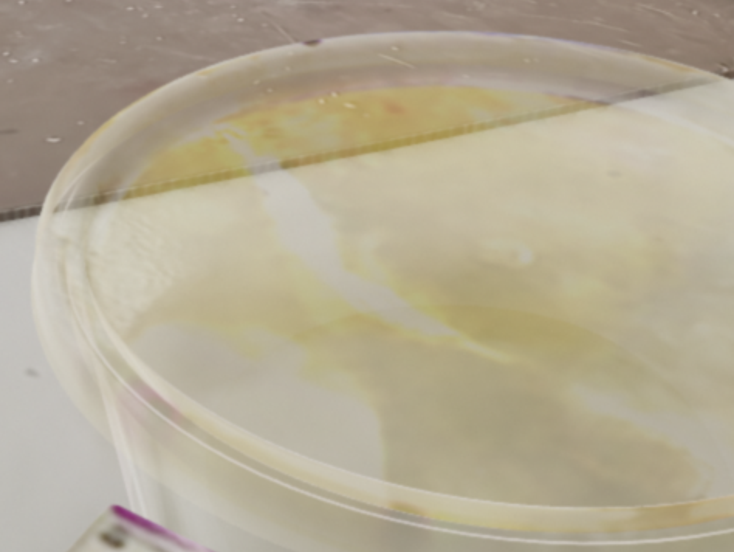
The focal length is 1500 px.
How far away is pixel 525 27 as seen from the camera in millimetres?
316

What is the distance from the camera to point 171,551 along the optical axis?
0.130 meters

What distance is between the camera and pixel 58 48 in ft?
0.973

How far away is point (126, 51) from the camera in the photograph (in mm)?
297

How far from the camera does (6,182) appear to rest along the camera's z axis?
251 mm

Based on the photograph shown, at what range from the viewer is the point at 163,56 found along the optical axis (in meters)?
0.296
